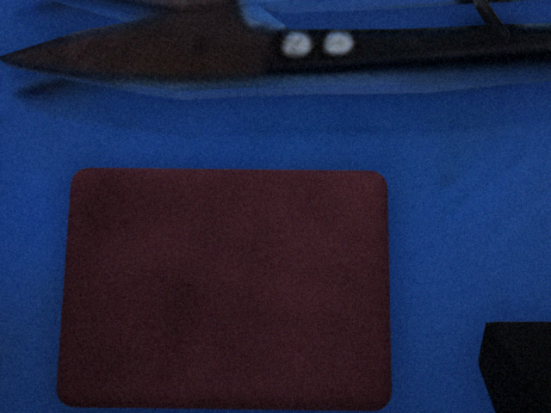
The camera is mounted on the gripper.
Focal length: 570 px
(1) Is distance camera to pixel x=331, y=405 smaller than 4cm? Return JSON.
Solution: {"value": false}
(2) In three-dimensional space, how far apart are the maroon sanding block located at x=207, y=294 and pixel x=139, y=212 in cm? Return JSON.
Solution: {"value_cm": 1.7}
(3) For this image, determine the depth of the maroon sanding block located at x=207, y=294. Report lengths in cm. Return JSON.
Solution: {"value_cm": 8.9}
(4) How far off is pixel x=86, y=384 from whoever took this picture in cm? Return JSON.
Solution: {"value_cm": 8.7}
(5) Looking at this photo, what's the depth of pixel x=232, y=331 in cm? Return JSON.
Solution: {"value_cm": 8.8}
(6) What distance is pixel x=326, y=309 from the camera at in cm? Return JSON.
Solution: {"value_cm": 8.8}
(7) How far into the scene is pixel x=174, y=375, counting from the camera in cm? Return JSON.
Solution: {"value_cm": 8.7}
